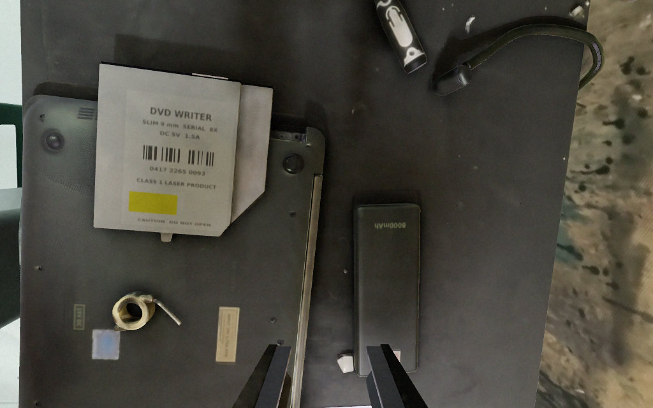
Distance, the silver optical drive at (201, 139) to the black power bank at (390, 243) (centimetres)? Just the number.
18.6
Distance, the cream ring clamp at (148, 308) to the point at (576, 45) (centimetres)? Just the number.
46.3
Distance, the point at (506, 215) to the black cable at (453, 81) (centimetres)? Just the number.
15.1
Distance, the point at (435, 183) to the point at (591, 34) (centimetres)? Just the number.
20.1
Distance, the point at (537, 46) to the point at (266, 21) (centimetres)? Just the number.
26.1
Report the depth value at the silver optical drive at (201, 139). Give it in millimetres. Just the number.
250
